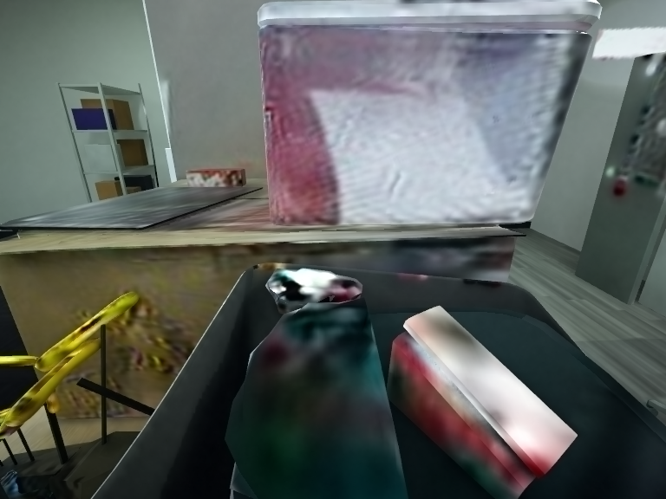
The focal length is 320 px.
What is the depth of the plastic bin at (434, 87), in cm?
45.1
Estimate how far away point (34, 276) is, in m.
0.460
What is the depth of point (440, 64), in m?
0.426
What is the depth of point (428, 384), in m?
0.205
